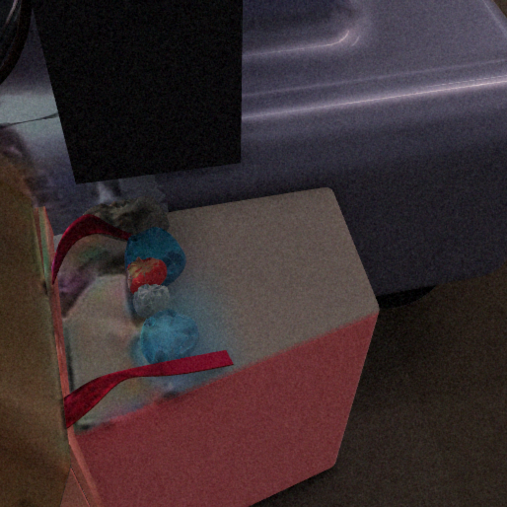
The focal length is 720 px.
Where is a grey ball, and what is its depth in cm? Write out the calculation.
Position in the image: (142, 305)
Edges: (133, 300), (168, 300)
Size in the image = 168 - 133 = 35 px
Real size ≈ 2.8 cm
Distance = focal length · real size / size in the image = 720 · 2.8 / 35 = 57.6 cm
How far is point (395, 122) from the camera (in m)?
0.678
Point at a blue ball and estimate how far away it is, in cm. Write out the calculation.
Position in the image: (160, 330)
Edges: (140, 340), (198, 329)
Size in the image = √((198 - 140)² + (340 - 329)²) = 59 px
Real size ≈ 4.6 cm
Distance = focal length · real size / size in the image = 720 · 4.6 / 59 = 56.1 cm
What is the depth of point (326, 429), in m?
0.771
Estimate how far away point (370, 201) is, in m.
0.729
